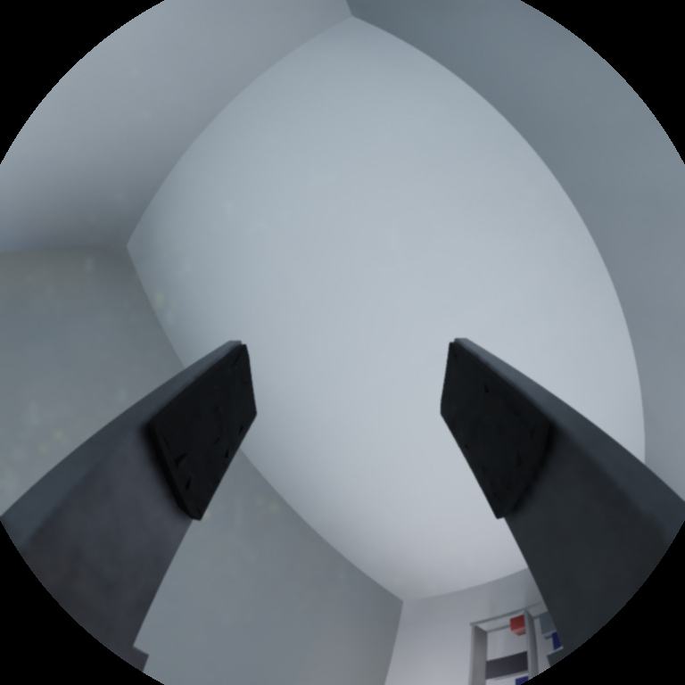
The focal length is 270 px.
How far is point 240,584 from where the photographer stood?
1.101m

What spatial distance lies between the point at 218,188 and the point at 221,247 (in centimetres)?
42.6

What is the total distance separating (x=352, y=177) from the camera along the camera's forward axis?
1.214 m

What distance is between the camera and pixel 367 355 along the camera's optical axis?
4.642 feet

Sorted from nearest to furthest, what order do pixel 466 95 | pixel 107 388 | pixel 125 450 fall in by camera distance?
pixel 125 450, pixel 466 95, pixel 107 388

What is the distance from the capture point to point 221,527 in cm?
131.2

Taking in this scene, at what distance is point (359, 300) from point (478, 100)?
1.393 meters

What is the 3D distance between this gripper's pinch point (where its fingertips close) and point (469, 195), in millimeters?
1399

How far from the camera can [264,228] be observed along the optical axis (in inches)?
55.52

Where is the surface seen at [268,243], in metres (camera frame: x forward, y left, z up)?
(1.424, 0.431, 0.575)

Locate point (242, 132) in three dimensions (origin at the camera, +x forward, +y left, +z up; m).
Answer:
(1.297, 0.670, 1.402)

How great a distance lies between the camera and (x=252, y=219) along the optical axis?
1.417 meters

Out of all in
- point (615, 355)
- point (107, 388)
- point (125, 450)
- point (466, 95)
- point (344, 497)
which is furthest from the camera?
point (344, 497)

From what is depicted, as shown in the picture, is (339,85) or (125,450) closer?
(125,450)

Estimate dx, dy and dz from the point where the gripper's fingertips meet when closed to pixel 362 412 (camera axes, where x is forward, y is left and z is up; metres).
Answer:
(1.423, -0.114, -0.393)

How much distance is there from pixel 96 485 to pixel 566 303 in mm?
1608

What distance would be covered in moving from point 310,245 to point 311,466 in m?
1.419

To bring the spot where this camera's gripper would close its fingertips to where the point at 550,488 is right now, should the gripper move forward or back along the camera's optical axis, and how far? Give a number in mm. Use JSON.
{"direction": "back", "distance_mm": 49}

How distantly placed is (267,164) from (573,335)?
2.022 metres

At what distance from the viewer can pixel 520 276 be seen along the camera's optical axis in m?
1.100

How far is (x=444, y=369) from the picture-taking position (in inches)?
51.82

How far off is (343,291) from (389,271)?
0.258 meters

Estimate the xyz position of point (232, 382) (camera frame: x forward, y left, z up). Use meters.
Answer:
(0.062, 0.027, -0.010)

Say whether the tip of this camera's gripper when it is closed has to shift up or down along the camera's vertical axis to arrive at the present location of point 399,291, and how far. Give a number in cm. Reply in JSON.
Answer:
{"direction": "up", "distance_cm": 26.8}

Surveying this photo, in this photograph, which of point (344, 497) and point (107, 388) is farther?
point (344, 497)

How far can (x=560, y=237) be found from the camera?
3.215 feet

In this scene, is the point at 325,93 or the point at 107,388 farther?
the point at 107,388
